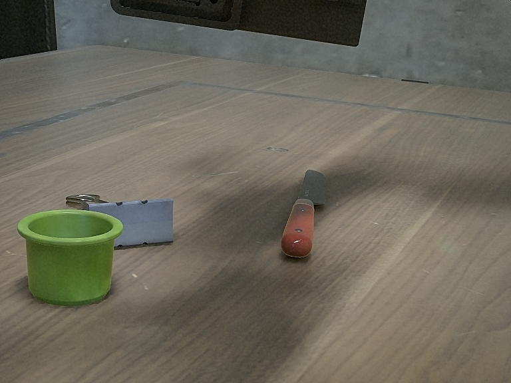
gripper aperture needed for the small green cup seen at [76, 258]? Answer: Approx. 4.1 centimetres
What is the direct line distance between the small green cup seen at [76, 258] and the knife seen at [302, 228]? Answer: Approx. 15.4 centimetres
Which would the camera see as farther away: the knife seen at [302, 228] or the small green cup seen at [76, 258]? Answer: The knife
